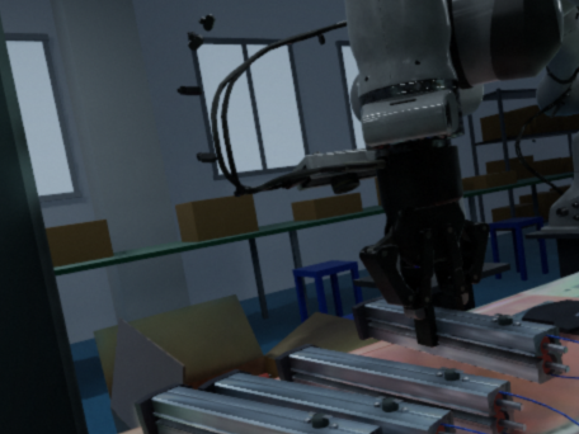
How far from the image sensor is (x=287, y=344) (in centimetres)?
105.3

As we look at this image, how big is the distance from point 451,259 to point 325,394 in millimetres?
169

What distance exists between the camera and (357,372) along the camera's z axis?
0.455 m

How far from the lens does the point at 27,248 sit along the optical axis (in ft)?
0.581

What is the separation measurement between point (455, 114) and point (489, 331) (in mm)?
178

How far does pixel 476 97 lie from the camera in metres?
0.989

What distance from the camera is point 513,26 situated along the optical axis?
1.551 feet

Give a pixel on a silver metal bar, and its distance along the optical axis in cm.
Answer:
[461,336], 45.2 cm

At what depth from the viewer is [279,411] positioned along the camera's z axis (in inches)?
15.42

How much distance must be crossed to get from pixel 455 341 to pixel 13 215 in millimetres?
383

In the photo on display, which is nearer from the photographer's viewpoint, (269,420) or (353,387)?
(269,420)

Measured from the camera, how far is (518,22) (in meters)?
0.470

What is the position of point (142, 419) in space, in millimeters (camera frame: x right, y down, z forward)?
(-121, 171, 474)

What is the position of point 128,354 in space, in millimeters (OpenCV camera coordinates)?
(-230, 202, 831)

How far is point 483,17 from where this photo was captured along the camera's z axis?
486mm

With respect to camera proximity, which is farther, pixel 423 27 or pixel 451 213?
pixel 451 213

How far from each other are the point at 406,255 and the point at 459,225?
0.204ft
